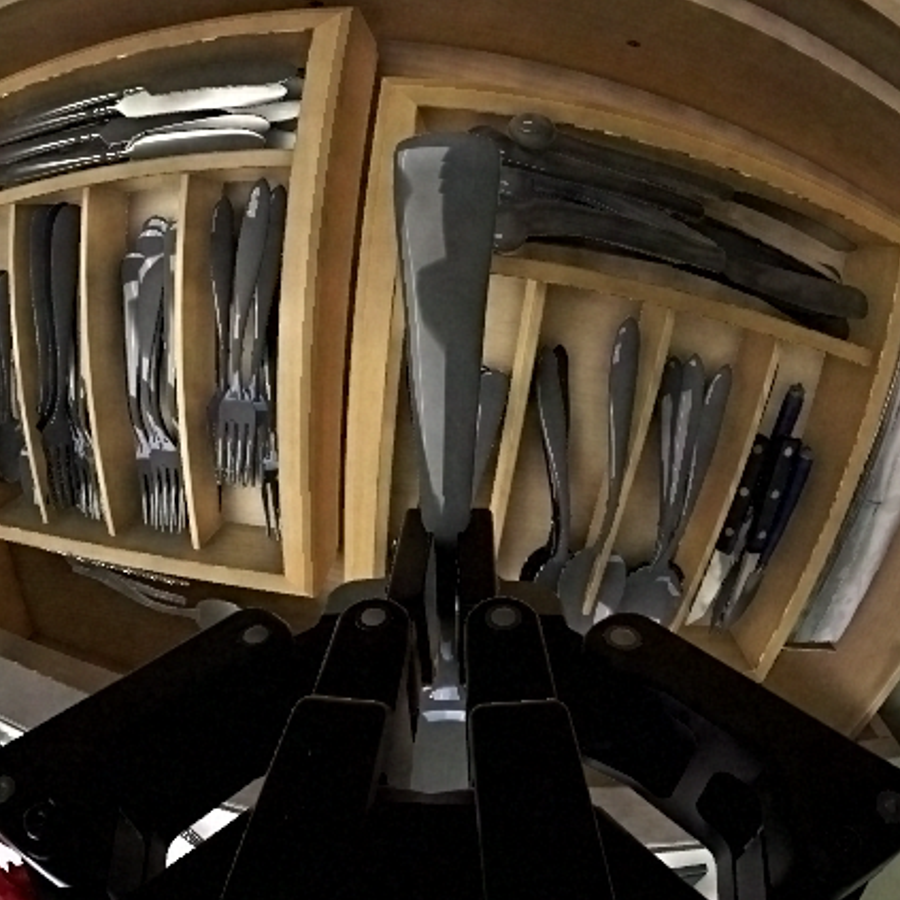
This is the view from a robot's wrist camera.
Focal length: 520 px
From the wrist camera's point of view, how high or low is the dark utensil at pixel (539, 130) relative to the gripper's aim? Answer: 122 millimetres up in the wrist view.
Robot, is the knife at pixel (771, 503) under 500 millimetres from your finger tips? (yes/no) Answer: yes
how much do we shift the wrist sideways to center the fingers on the dark utensil at pixel (539, 130) Answer: It comes to 34 millimetres right.
How far forward of the tool tip is the dark utensil at pixel (539, 130), along the tool axis? Answer: Looks like 111 millimetres.
